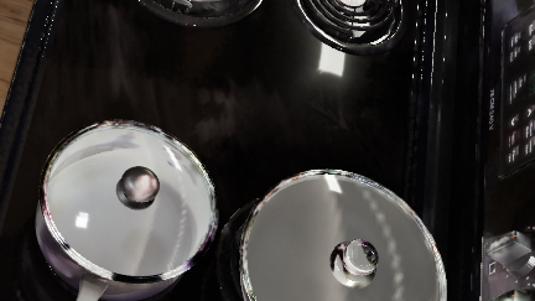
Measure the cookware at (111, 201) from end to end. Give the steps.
Real size ≈ 19.7 cm
Endpoints: (39, 201), (217, 201)
Size in pixels = 217 - 39 = 178 px
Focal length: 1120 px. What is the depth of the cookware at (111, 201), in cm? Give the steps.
Depth = focal length × real size / size in pixels = 1120 × 19.7 / 178 = 124.0 cm
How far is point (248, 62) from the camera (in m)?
1.503
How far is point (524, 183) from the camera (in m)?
1.311
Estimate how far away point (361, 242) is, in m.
1.302
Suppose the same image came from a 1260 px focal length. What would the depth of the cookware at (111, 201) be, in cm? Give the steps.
Depth = focal length × real size / size in pixels = 1260 × 19.7 / 178 = 139.4 cm
